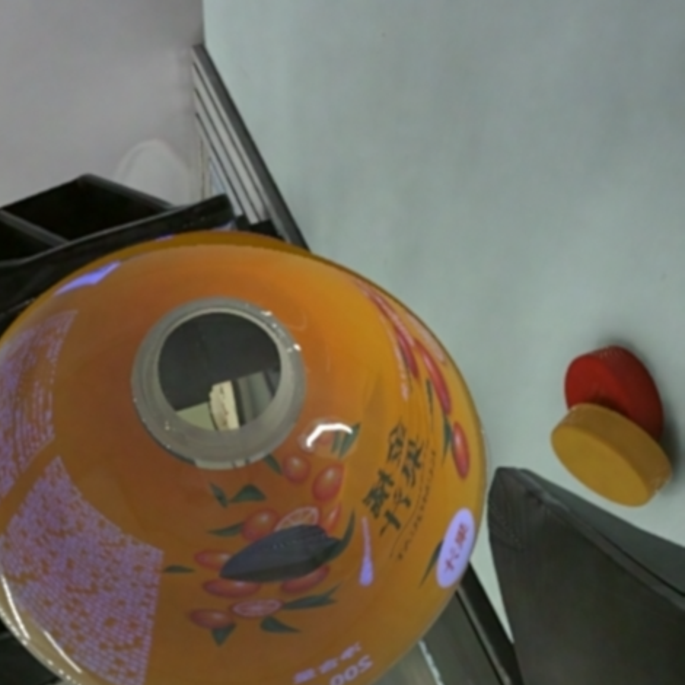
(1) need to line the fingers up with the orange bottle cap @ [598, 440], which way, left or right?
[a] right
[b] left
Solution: [a] right
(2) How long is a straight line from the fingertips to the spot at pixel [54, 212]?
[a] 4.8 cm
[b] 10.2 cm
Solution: [b] 10.2 cm
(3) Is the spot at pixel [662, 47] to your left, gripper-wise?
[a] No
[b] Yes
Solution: [a] No
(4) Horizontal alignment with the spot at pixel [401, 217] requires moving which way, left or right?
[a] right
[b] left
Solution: [a] right
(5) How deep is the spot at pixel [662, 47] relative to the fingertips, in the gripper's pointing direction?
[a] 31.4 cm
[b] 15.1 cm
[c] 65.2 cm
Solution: [b] 15.1 cm
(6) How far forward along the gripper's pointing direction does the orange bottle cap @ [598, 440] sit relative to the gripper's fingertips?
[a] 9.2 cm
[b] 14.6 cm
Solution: [a] 9.2 cm
